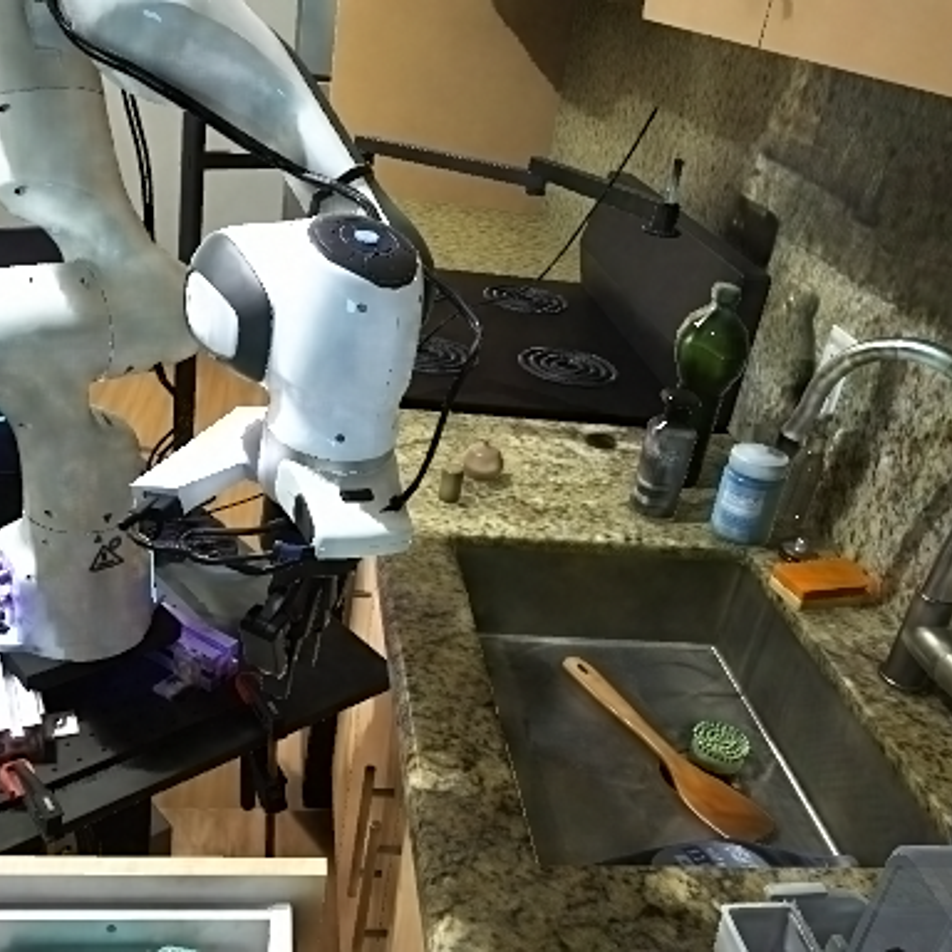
What's the minimum gripper opening that fits around the green scrub brush located at (722, 757) (m)? Just the number.
Answer: 0.06
How wide is the small dark bottle located at (650, 502), so I know how far to open the claw (m)? Just the number.
Answer: 0.06
Of the two, the orange sponge located at (846, 586) and the tap spout located at (923, 635), which one is farther back?
Answer: orange sponge
Measure longest side of the orange sponge located at (846, 586). Give it in m. Just the number.
Answer: 0.11
